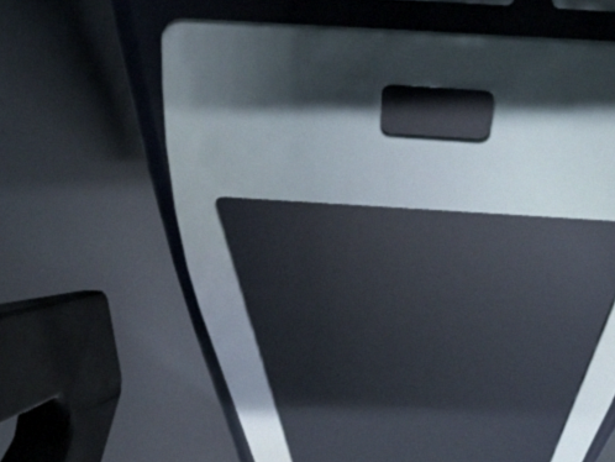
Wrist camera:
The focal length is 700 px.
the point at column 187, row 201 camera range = 0.071 metres
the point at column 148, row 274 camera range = 0.117 metres
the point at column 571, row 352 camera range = 0.079 metres
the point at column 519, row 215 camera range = 0.068 metres
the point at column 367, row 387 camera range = 0.087 metres
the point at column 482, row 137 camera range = 0.063 metres
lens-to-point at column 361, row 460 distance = 0.097 metres
